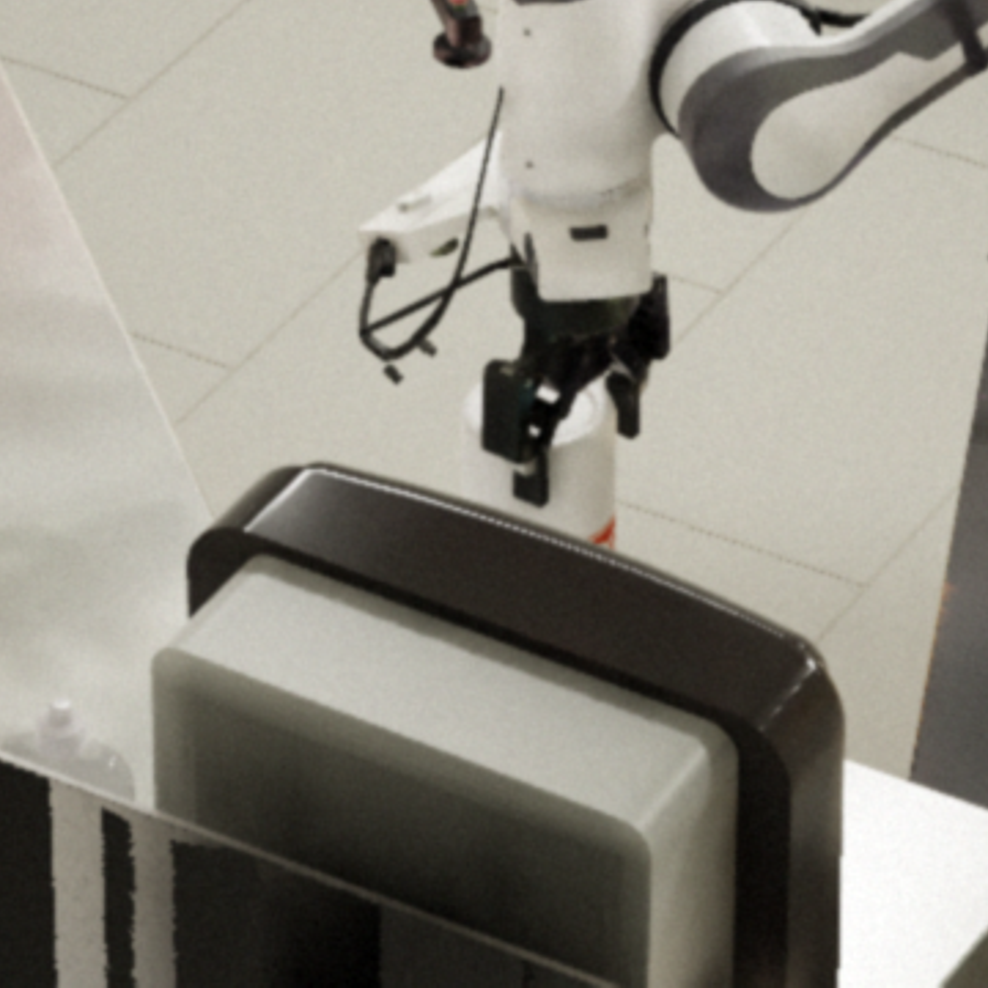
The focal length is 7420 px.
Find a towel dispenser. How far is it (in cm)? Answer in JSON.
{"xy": [558, 802], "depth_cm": 354.9}
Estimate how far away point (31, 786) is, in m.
3.738
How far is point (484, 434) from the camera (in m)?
4.281
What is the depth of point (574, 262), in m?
4.183
